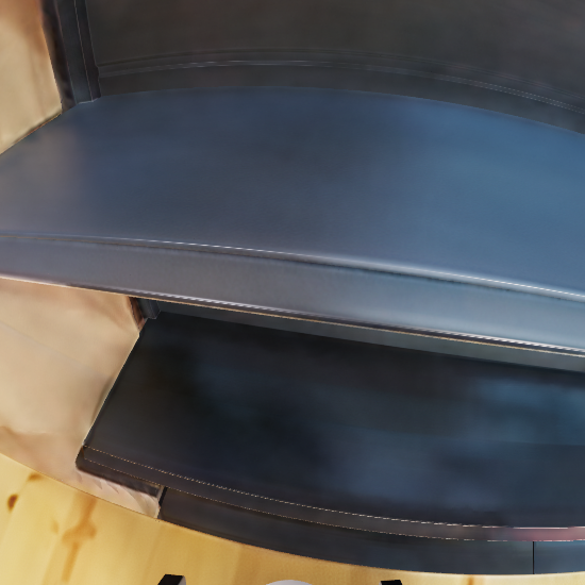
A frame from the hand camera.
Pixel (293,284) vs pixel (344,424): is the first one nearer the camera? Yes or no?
Yes.
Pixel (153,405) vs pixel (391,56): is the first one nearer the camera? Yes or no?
No.
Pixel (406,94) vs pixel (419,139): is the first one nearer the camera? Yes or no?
No.
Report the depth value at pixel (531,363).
0.629 m from the camera.
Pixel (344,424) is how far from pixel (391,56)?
Approximately 0.489 m.
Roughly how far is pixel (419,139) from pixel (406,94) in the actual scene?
Somewhere around 0.139 m.
